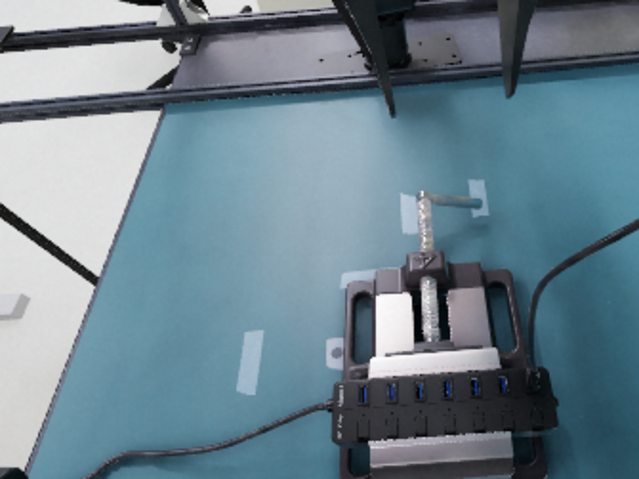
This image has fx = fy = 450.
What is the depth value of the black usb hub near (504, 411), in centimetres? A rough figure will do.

~29 centimeters

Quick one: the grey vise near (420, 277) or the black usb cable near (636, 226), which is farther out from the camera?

the grey vise

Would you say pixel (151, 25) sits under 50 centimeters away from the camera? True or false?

false

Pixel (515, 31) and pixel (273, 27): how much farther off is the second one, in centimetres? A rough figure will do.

~54 centimeters

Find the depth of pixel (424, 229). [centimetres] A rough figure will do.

~41 centimeters

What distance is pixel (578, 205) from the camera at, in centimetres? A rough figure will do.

~43 centimeters

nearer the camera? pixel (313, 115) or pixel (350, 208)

pixel (350, 208)

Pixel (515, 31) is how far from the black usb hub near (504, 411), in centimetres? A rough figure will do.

~24 centimeters

